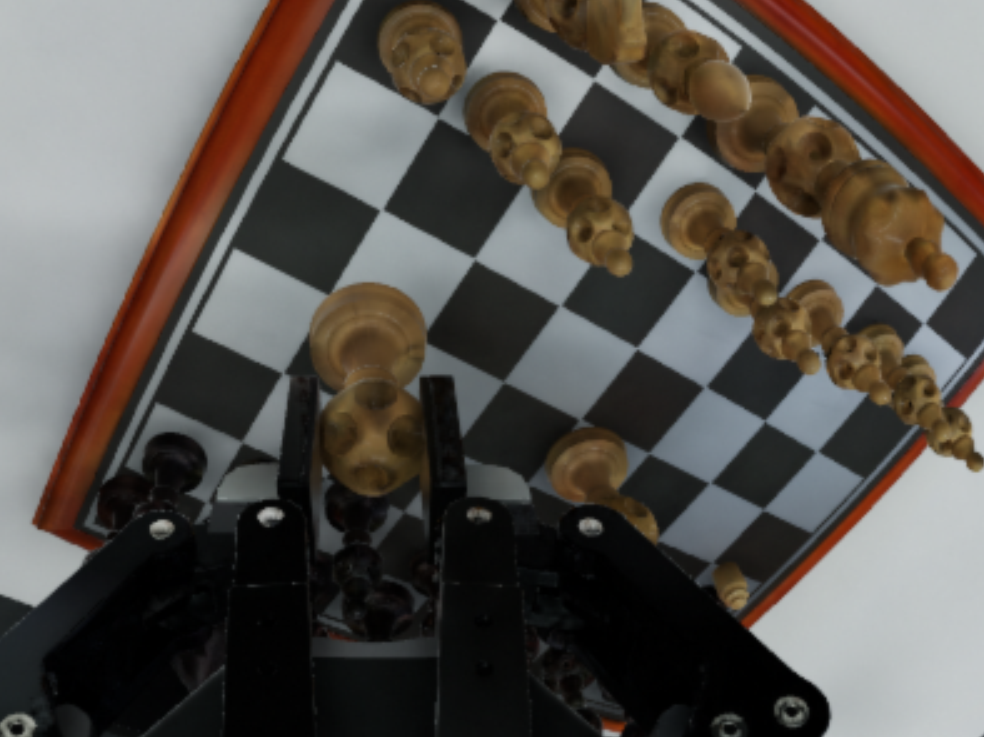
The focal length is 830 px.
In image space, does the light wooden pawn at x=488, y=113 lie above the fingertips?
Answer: Yes.
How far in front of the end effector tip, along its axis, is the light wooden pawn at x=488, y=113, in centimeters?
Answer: 11.1 cm.
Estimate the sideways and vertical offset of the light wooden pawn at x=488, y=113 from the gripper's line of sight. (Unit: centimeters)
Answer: Right 3.7 cm and up 4.1 cm.
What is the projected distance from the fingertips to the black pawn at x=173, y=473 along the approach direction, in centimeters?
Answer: 10.6 cm.
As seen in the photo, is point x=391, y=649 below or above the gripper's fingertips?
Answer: Below.
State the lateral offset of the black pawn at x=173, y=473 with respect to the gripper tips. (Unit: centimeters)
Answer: Left 8.2 cm.
